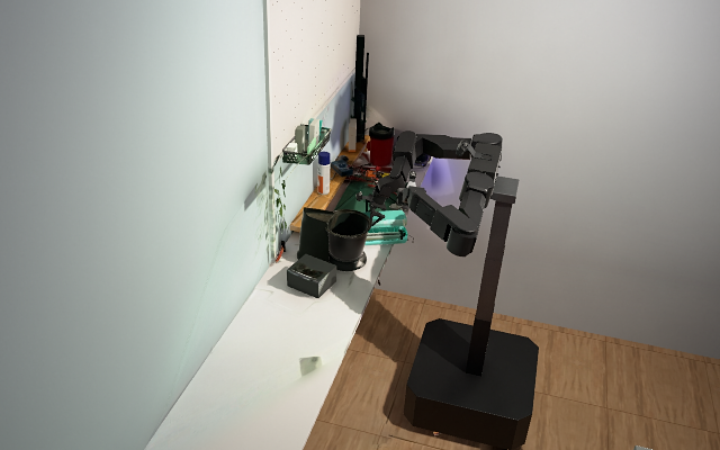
Is the red thermos jug located at (379,143) at a shallower depth than the black round container located at (350,222)? Return JSON.
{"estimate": false}
Does the teal housing located at (398,218) appear closer to the camera than the spot at pixel (228,45) in this picture? Return JSON.
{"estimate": false}
Say whether the spot at pixel (192,182) sits closer to the lens than the spot at pixel (402,290) does. Return JSON.
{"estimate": true}
Is the gap between the camera and the spot at pixel (393,50) smaller than 800 centimetres? Return JSON.
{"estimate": true}
Can you measure the teal housing located at (398,218) to the red thermos jug located at (379,143), in centimeters? Return JSON.
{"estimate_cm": 68}
